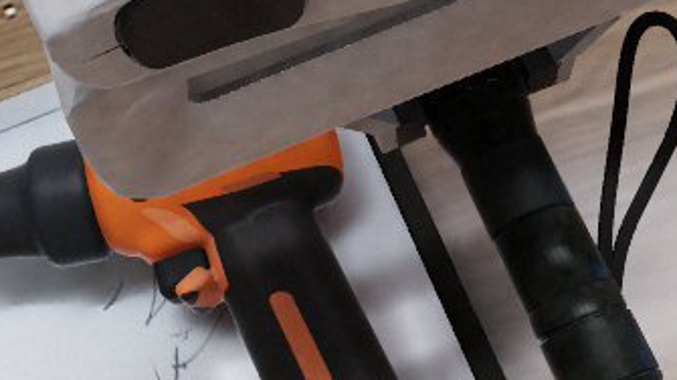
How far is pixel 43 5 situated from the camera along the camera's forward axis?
0.13 m

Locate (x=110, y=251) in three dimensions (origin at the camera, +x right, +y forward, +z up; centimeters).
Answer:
(-8.9, 34.0, -2.4)

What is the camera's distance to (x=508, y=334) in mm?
354

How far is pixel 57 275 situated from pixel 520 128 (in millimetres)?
217

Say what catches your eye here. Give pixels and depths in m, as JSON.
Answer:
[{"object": "black flashlight", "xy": [576, 290], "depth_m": 0.231}]

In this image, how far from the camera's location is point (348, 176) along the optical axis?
0.37 metres

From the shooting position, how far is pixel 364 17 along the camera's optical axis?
18.7 centimetres

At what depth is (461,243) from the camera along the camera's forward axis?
36.9 centimetres

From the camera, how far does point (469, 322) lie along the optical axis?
13.60 inches

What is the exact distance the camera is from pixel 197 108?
19.0 cm

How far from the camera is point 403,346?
1.134ft

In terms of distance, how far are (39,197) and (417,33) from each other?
0.18m

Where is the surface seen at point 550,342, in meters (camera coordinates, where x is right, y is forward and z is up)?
(0.055, 0.233, -0.040)
